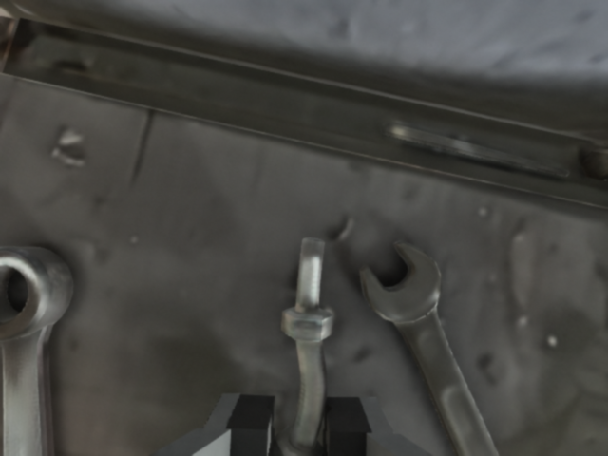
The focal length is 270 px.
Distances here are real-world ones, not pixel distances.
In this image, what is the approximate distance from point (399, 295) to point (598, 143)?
12.5 centimetres

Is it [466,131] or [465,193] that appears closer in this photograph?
[465,193]

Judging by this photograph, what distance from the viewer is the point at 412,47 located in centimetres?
11.3

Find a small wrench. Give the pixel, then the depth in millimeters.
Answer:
(461, 412), 92 millimeters

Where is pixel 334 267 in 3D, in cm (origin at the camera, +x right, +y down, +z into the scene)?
(1.2, 1.5, 10.1)

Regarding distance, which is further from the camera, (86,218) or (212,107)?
(212,107)

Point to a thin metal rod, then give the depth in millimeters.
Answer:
[421, 137], 121 millimeters

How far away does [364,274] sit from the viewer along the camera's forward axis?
95mm

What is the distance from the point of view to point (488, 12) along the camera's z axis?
92 mm

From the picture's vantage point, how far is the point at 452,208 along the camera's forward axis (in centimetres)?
10.2

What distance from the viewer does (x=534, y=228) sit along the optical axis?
101 millimetres

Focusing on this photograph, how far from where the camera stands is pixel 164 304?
100 mm

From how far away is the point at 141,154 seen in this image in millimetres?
104

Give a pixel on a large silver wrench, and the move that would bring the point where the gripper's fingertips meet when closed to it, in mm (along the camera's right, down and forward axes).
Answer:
(23, 343), offset (-96, -15, 16)

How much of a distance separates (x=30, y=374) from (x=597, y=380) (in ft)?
0.653

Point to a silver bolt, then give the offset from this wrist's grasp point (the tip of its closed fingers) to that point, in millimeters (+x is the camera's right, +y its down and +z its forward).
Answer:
[310, 323], offset (3, -31, -10)

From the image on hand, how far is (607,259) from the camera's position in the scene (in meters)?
0.100

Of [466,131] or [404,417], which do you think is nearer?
[404,417]

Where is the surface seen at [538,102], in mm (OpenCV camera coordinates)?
(109, -59, 126)

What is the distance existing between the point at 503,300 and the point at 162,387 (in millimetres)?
129

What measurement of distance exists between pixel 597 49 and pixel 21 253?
21.0cm
